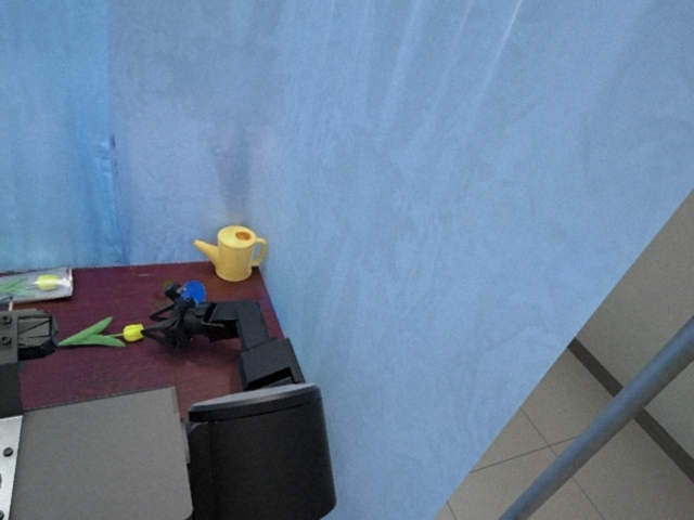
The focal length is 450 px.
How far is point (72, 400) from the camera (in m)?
0.863
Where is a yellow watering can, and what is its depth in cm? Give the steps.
Pixel: (227, 262)
Edges: (213, 265), (253, 232)
Apparent span = sqrt((253 - 213)^2 + (265 - 232)^2) = 52 px
True span: about 13.7 cm
Distance from the camera = focal length * true span / apparent span = 450 * 13.7 / 52 = 118.6 cm
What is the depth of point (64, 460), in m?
0.311
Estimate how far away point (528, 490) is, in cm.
55.9
